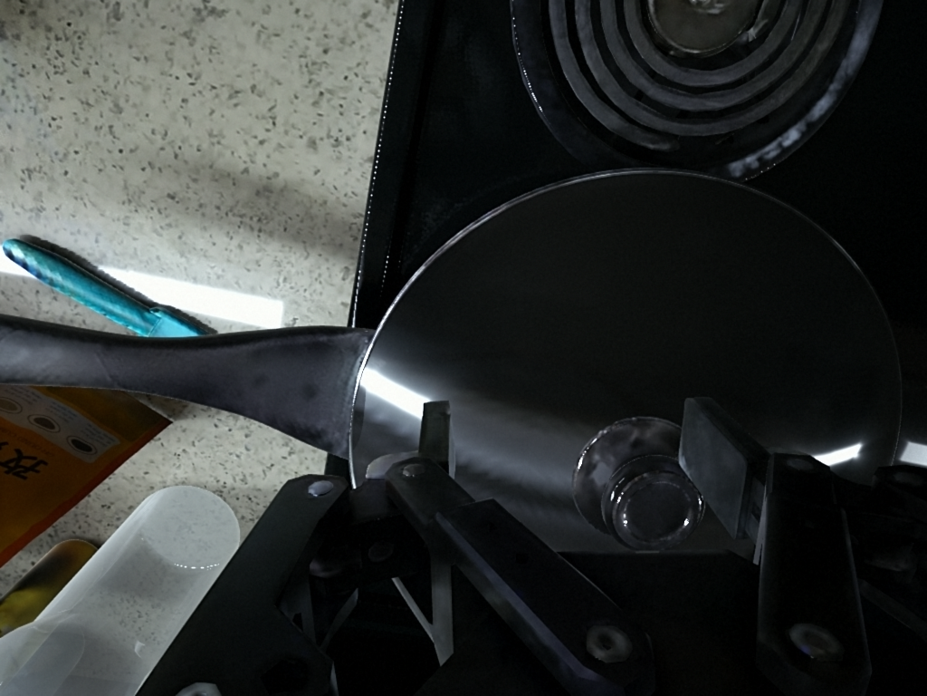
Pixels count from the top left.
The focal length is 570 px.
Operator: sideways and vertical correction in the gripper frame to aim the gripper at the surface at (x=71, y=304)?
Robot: The gripper should go 28.1cm left and 1.4cm down.
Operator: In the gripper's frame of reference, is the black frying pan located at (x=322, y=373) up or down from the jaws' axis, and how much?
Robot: Go 1.7cm down.
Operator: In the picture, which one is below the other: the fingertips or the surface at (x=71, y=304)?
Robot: The fingertips appear below the surface at (x=71, y=304) in the picture.
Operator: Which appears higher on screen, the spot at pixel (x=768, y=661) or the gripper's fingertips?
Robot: The gripper's fingertips are higher in the image.
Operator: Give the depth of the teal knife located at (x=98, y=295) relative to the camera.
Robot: About 35.5cm from the camera.
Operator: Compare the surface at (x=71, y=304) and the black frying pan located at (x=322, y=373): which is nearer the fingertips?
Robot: I'd say the black frying pan located at (x=322, y=373).
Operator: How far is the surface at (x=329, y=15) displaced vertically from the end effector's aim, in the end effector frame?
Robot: You need 15.4cm up.
